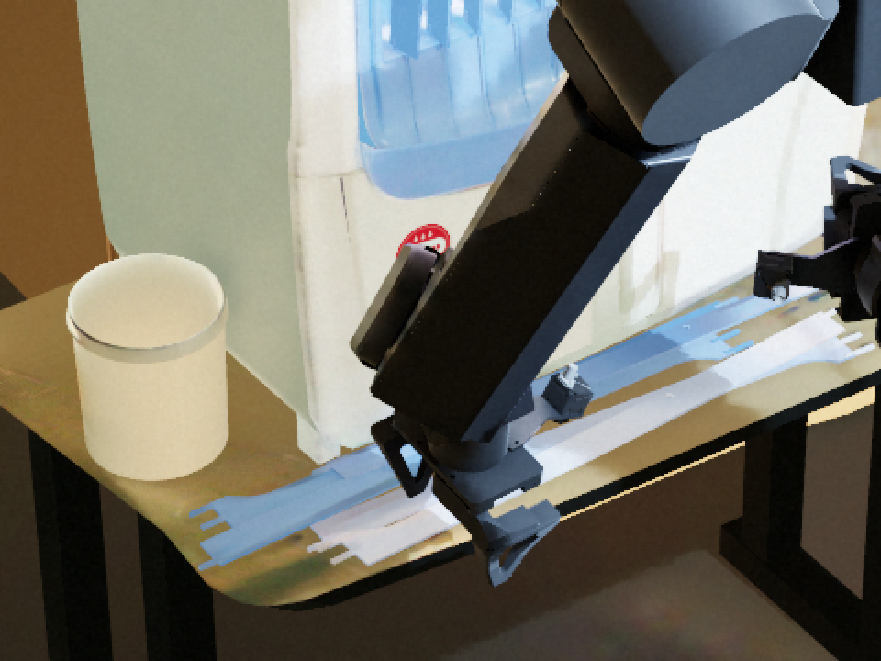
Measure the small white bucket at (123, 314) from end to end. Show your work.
Physical size ≈ 17.0 cm
Edge pixels: (146, 255), (146, 480)
Size in the image = 480 - 255 = 225 px
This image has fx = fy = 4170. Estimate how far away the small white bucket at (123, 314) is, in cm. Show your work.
Distance from the camera = focal length · physical size / size in the image = 4170 · 17.0 / 225 = 315.1 cm
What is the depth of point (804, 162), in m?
3.25
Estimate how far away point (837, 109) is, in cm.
324.5
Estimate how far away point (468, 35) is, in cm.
296.0
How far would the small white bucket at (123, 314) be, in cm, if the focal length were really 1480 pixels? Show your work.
Distance from the camera = focal length · physical size / size in the image = 1480 · 17.0 / 225 = 111.8 cm
